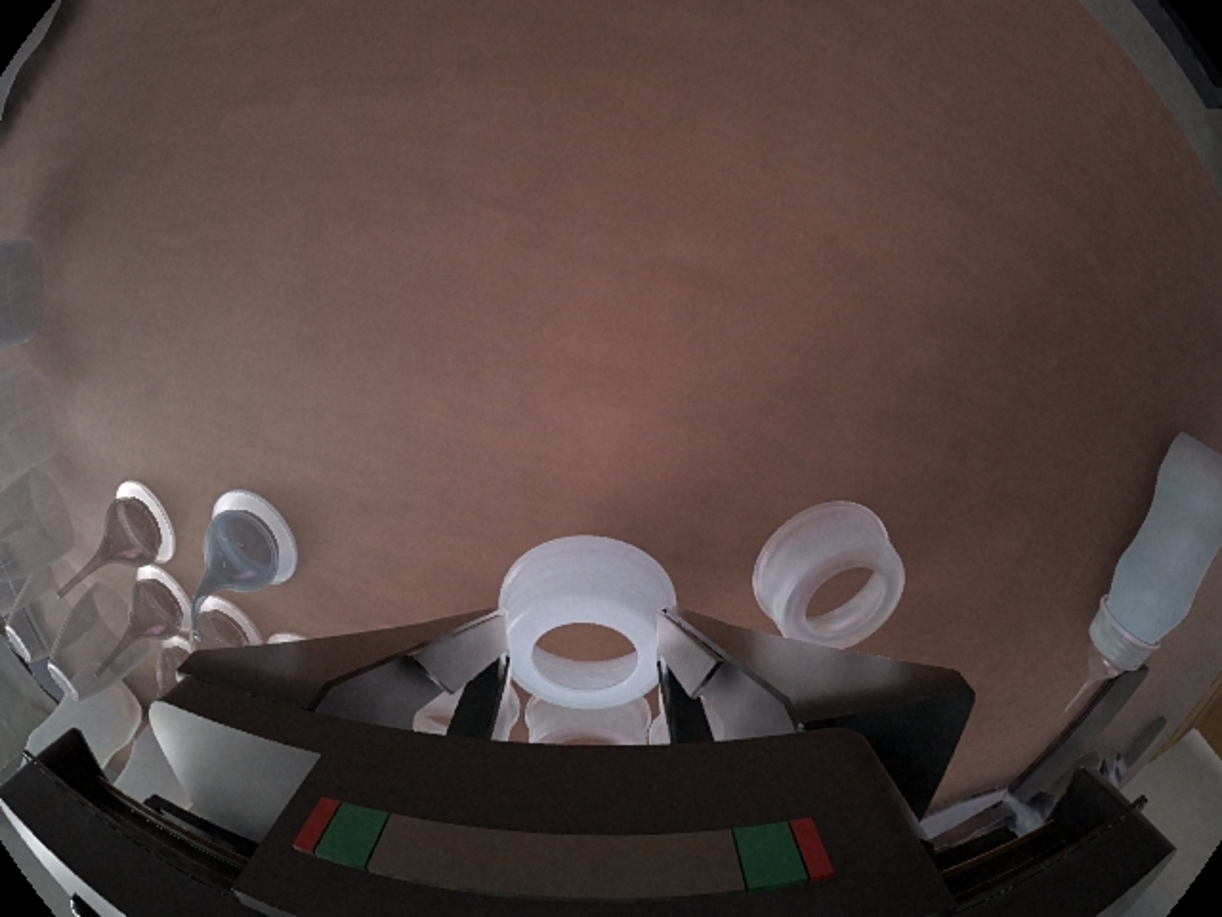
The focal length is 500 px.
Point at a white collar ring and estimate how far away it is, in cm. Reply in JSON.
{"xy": [537, 600], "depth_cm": 9.8}
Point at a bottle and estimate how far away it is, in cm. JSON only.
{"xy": [1146, 585], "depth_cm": 12.0}
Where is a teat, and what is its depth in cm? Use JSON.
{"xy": [249, 528], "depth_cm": 11.6}
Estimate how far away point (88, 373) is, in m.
0.104
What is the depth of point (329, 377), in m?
0.111
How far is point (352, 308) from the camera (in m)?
0.105
